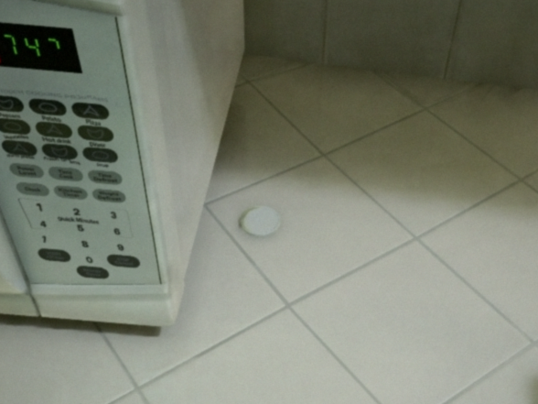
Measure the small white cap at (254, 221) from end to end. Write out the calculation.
Physical size ≈ 2.8 cm
Opposite edges: (239, 221), (279, 221)
Size in pixels = 279 - 239 = 40 px
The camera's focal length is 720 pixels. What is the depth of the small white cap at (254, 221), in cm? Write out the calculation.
Depth = focal length × physical size / size in pixels = 720 × 2.8 / 40 = 50.4 cm
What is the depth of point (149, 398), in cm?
41.2
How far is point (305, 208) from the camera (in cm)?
52.3
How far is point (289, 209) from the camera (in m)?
0.521
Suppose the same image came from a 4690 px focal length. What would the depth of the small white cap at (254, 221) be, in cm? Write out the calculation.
Depth = focal length × physical size / size in pixels = 4690 × 2.8 / 40 = 328.3 cm
